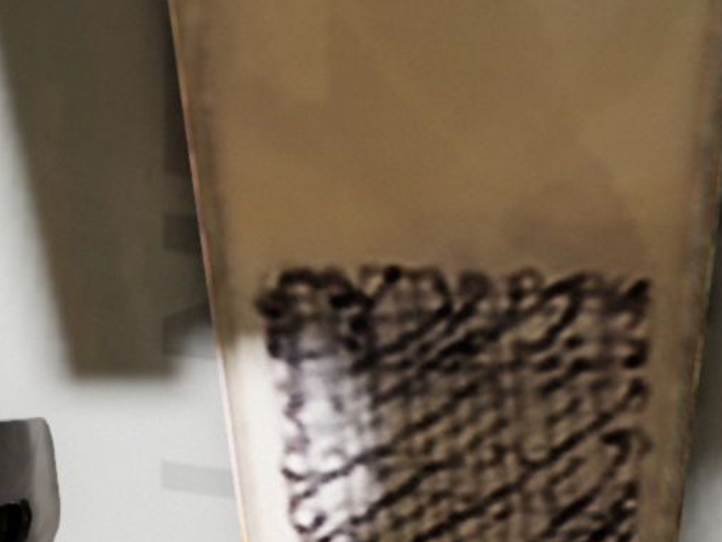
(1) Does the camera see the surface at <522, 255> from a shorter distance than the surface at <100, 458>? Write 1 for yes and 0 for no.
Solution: 1
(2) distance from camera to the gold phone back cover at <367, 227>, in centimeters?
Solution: 11.7 centimeters
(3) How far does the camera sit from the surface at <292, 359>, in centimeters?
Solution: 12.7 centimeters
